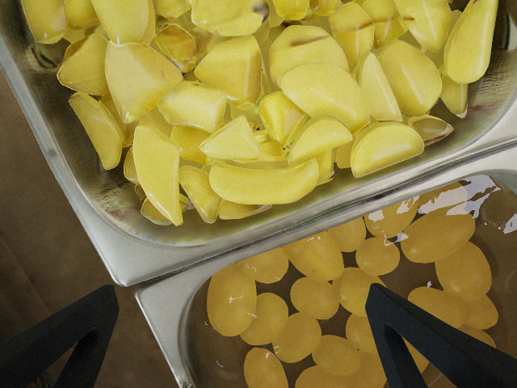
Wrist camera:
After a 48 mm push forward along its pointing axis, is the end effector still shy of the potato wedge at 258,181?
Yes
My fingers need to get to pixel 234,25. Left or right, up or down, forward or back, by how much each?
It needs 5 mm to the left, 108 mm up and 127 mm forward.
how far should the hand go to the side and up or down to be in front of the potato wedge at 258,181
8 mm to the right and 14 mm up.
What left/right and up/down correction puts pixel 292,22 dead ahead of the jaws?
You'd go 38 mm to the right and 115 mm up.
How far to the left or right of where the gripper is pointing is pixel 256,233?
Roughly 7 mm to the right for pixel 256,233.
